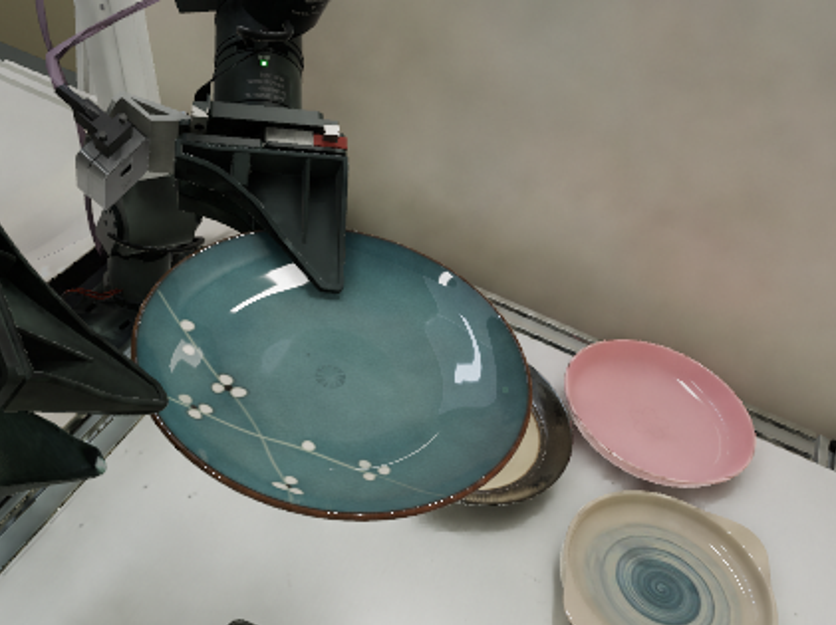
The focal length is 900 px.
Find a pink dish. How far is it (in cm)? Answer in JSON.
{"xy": [670, 405], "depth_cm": 96.3}
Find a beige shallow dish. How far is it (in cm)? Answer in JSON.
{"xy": [636, 588], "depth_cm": 78.2}
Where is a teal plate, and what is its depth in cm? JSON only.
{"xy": [269, 352], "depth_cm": 49.8}
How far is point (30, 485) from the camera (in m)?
0.387
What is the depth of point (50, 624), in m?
0.685
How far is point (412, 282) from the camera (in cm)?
54.0
